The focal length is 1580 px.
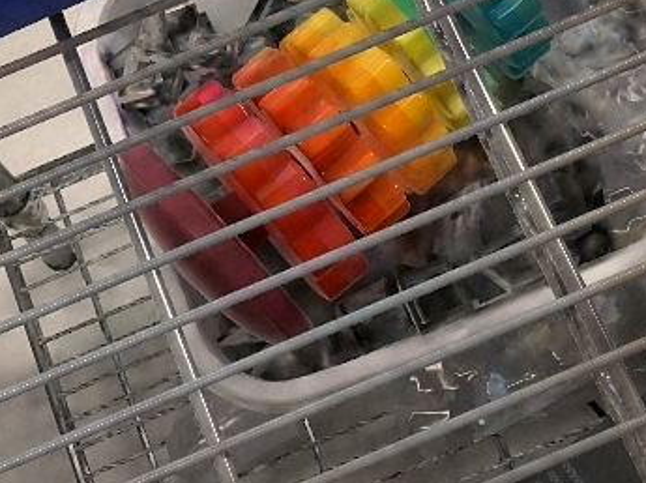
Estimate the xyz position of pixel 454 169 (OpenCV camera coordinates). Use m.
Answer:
(0.082, -0.045, 0.987)

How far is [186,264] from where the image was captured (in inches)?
34.02

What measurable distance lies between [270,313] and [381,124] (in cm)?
12.0

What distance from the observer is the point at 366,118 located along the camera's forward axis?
88.2 centimetres

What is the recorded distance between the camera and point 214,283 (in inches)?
33.73

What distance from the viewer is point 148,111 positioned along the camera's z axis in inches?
39.58

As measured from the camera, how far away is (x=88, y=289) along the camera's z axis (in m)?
0.477

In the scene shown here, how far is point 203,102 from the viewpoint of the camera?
89.9 centimetres

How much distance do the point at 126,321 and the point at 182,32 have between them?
29.7 centimetres

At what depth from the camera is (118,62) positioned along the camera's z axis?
101.0 centimetres

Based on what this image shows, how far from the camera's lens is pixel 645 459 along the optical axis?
1.481ft

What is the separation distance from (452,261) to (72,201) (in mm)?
418

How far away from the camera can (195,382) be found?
464mm

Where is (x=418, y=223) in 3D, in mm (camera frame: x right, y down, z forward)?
(28, -5, 471)

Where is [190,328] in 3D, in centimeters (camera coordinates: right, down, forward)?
(-7.9, 5.1, 94.4)
